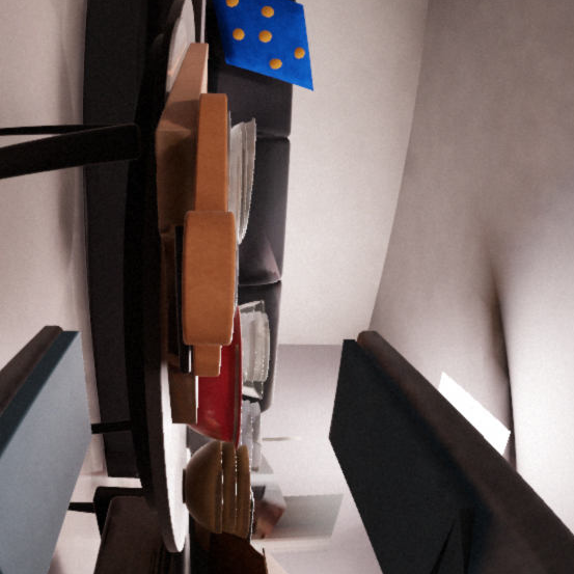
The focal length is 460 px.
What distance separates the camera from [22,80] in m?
0.927

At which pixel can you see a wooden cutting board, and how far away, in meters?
(205, 327), 0.132 meters

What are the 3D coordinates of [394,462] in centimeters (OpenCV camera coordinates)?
(1.4, 2.1, 5.3)

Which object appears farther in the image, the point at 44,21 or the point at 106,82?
the point at 106,82

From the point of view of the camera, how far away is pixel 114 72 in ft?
4.757

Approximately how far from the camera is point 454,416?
5.2 cm

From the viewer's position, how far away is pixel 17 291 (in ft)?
3.221

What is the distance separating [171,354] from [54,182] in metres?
1.167

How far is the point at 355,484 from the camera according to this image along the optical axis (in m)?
0.066

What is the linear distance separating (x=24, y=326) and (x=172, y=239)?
3.179ft

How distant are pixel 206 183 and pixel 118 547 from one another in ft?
3.432

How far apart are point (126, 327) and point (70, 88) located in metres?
1.323

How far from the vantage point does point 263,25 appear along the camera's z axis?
165.8 cm

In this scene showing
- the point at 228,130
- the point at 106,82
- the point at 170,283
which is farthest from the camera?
the point at 106,82

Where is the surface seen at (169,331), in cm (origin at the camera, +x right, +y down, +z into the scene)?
(-8.2, 3.1, 31.4)

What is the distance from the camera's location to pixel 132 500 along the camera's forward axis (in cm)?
109.4

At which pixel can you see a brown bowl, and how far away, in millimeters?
(207,504), 521 millimeters

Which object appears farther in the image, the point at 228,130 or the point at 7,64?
the point at 7,64

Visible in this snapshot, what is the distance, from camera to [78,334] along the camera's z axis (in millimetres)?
68
